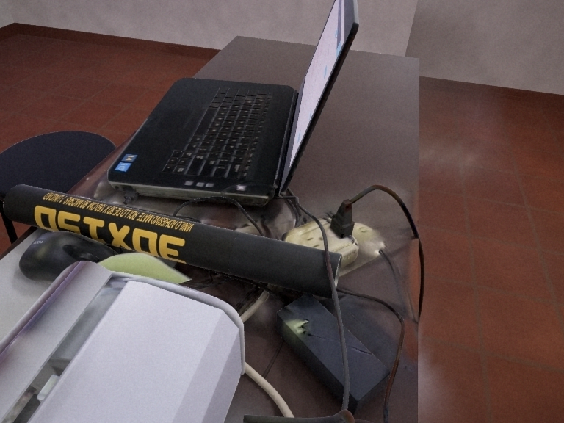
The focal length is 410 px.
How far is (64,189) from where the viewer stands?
3.422 ft

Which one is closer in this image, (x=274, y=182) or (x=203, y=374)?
(x=203, y=374)

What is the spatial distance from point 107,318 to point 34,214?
28.9cm

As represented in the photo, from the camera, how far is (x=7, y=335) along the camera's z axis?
0.269m

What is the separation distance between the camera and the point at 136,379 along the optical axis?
0.252 metres

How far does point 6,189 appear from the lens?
103.6cm

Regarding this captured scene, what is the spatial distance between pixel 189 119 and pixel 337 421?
1.795 feet

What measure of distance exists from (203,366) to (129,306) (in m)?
0.068

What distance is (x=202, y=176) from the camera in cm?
58.0

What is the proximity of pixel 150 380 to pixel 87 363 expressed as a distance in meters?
0.041

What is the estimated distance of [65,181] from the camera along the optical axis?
107.1 cm

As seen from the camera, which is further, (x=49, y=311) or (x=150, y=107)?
(x=150, y=107)

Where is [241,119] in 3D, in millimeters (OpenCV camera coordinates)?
(-69, -160, 709)

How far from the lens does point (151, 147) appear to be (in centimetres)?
63.1

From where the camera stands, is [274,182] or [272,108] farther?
[272,108]

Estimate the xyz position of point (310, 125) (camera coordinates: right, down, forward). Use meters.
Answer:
(0.033, -0.100, 0.480)

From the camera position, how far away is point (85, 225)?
479 millimetres
